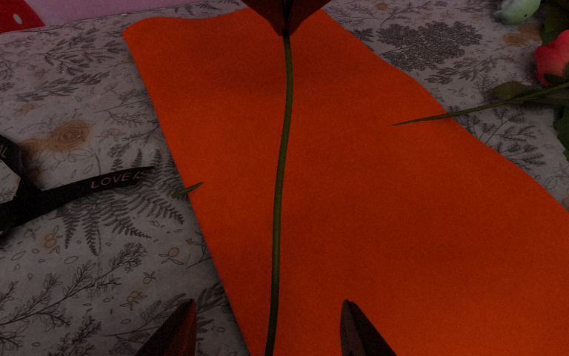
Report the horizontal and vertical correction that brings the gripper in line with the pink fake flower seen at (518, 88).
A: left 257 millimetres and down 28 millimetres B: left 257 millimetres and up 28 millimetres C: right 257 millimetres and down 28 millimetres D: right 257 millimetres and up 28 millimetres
D
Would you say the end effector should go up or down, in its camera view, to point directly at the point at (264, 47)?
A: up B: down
A
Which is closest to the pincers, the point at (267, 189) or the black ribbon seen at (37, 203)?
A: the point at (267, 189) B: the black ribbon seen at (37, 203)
A
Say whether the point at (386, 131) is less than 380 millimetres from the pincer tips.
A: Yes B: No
A
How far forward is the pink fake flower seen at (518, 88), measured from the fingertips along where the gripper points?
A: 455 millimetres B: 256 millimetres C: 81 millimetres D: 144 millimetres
B
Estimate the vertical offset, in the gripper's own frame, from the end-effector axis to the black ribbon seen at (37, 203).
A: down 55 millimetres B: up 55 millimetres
A
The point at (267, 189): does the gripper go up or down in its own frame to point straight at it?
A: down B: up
A
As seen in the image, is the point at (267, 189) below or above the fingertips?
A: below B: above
B
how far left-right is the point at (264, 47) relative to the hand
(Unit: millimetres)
Left 18 millimetres.
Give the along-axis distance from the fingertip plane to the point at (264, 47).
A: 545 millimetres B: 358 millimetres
B
